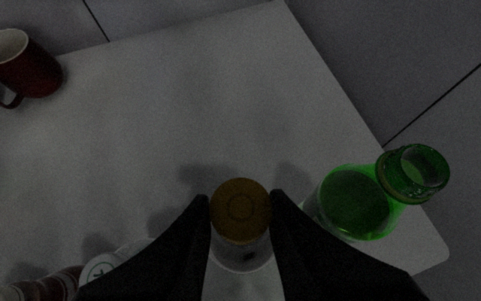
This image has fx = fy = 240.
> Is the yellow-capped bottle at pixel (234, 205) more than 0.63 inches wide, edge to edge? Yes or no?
yes
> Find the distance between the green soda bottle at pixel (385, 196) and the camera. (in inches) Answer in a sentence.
The range from the camera to the green soda bottle at pixel (385, 196) is 5.5 inches.
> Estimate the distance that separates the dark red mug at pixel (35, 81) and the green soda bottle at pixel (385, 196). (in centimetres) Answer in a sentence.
A string stretched from the dark red mug at pixel (35, 81) to the green soda bottle at pixel (385, 196) would measure 52.3 centimetres.
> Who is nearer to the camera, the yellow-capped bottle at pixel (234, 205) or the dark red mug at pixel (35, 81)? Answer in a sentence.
Out of the yellow-capped bottle at pixel (234, 205) and the dark red mug at pixel (35, 81), closest to the camera is the yellow-capped bottle.
